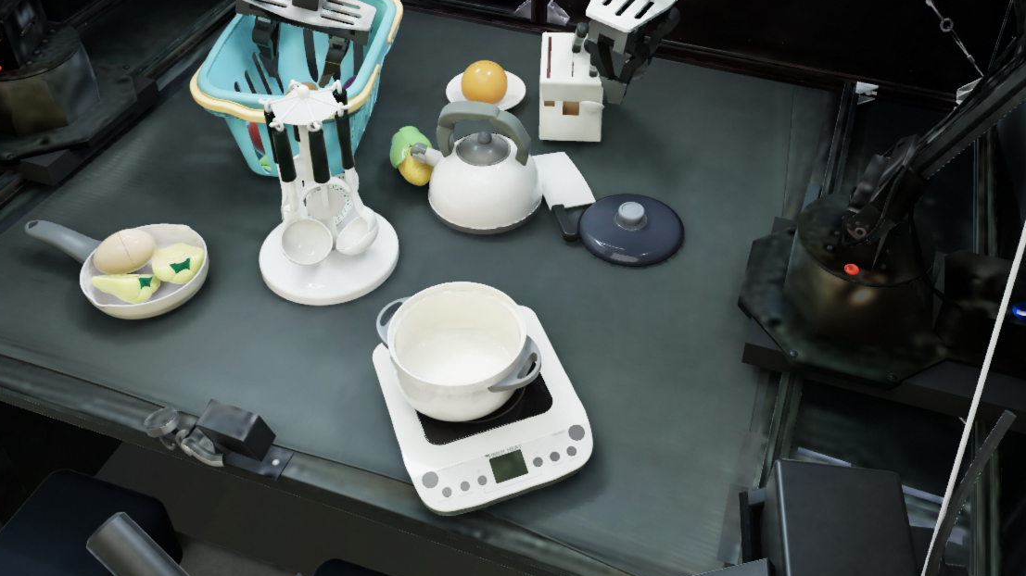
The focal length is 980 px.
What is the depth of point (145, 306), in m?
0.922
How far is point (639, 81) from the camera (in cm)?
130.7
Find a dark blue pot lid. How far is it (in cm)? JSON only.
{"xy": [639, 237], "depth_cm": 104.3}
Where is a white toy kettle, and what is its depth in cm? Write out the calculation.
Location: (505, 197)
Edges: (453, 102), (503, 232)
Apparent size = √((503 − 453)² + (232 − 102)²) = 139 px
True size ≈ 15.0 cm
Depth = focal length × true size ÷ apparent size = 980 × 15.0 ÷ 139 = 105.8 cm
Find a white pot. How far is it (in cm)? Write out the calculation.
Location: (475, 337)
Edges: (395, 375), (526, 323)
Apparent size = √((526 − 395)² + (375 − 323)²) = 141 px
True size ≈ 11.6 cm
Depth = focal length × true size ÷ apparent size = 980 × 11.6 ÷ 141 = 80.6 cm
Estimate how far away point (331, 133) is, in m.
1.064
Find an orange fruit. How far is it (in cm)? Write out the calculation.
Location: (486, 80)
Edges: (461, 79), (507, 86)
Apparent size = √((507 − 461)² + (86 − 79)²) = 47 px
True size ≈ 5.8 cm
Depth = focal length × true size ÷ apparent size = 980 × 5.8 ÷ 47 = 120.9 cm
